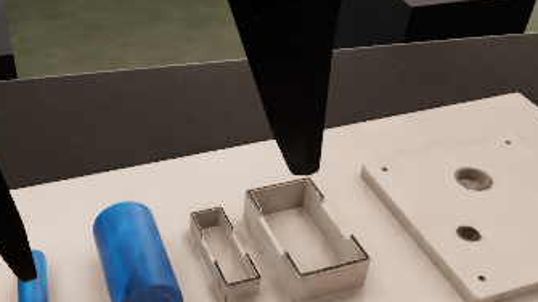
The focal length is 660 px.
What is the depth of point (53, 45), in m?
2.069
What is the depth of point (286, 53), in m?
0.200
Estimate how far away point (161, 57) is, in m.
2.024
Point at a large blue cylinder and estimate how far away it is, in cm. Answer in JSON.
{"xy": [146, 283], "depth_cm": 29.3}
